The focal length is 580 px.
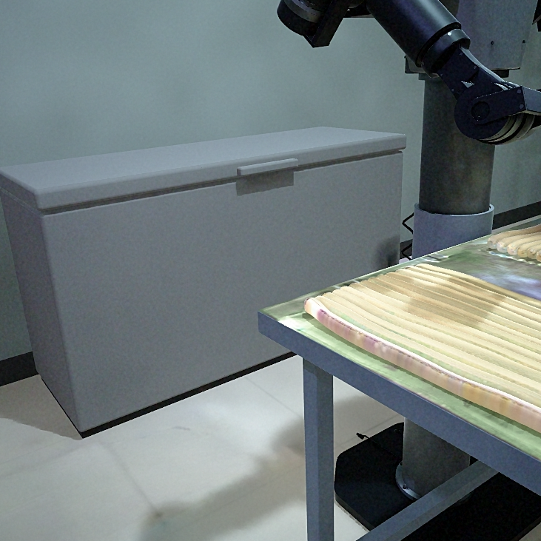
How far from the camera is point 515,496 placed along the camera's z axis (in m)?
1.556

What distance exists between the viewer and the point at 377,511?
5.008 feet

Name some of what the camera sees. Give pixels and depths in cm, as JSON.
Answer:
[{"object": "cream rounded rod", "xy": [428, 342], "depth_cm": 75.6}]

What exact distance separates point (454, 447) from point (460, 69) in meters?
1.011

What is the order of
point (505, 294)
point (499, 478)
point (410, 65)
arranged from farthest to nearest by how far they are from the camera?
point (499, 478) → point (410, 65) → point (505, 294)

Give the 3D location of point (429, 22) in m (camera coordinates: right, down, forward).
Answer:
(0.227, -0.353, 0.824)

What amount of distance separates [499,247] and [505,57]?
382 mm

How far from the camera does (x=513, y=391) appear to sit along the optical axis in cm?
64.6

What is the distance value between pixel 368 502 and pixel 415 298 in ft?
2.851

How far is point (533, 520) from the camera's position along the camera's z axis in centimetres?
147.3

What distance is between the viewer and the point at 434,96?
123.5 cm

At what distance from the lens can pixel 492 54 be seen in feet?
3.734

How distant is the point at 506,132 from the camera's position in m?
0.775

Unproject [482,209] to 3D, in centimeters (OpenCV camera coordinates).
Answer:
(47.4, -13.6, 129.1)

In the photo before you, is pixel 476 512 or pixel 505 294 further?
pixel 476 512

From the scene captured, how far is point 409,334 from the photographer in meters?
0.779

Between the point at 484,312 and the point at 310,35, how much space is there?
566 mm

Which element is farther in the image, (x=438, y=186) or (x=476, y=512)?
(x=476, y=512)
